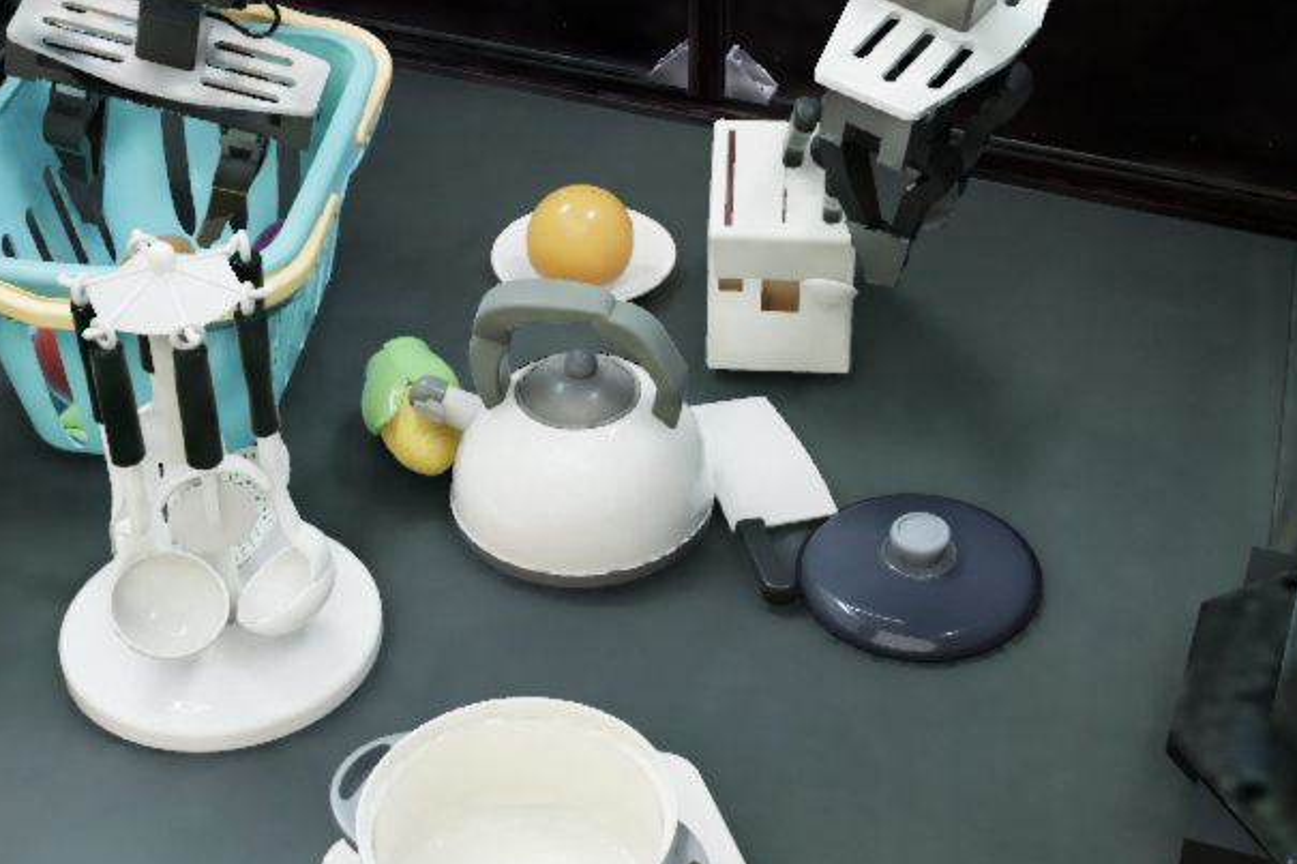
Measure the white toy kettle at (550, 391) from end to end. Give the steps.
Actual size ~ 15.0 cm
Opposite edges: (507, 281), (625, 582)
Size in pixels = sqrt((625 - 507)**2 + (582 - 281)**2) = 323 px
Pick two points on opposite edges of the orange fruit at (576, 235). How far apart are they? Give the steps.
Actual size ~ 5.8 cm
Opposite edges: (527, 228), (634, 245)
Size in pixels = sqrt((634 - 527)**2 + (245 - 228)**2) = 108 px
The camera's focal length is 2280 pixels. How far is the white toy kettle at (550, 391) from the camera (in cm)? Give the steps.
Distance from the camera = focal length * actual size / size in pixels = 2280 * 15.0 / 323 = 105.9 cm
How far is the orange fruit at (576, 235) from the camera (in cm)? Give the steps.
Distance from the camera = focal length * actual size / size in pixels = 2280 * 5.8 / 108 = 122.4 cm
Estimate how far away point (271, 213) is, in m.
1.251
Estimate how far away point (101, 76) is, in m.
1.091
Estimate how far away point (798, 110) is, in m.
1.073
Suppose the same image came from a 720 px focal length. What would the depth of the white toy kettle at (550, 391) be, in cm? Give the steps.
Distance from the camera = focal length * actual size / size in pixels = 720 * 15.0 / 323 = 33.4 cm
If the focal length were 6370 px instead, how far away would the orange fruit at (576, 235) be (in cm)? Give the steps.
Distance from the camera = focal length * actual size / size in pixels = 6370 * 5.8 / 108 = 342.1 cm
